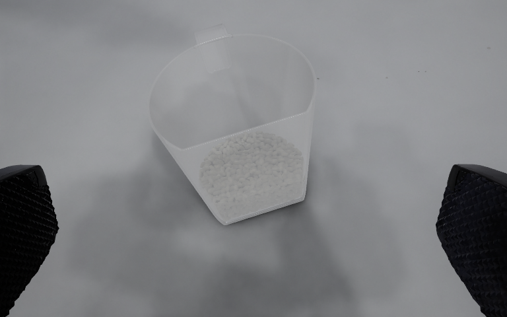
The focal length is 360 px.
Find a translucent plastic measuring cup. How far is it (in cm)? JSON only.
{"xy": [221, 105], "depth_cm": 20.0}
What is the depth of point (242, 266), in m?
0.19
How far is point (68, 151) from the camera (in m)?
0.25
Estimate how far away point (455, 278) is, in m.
0.17
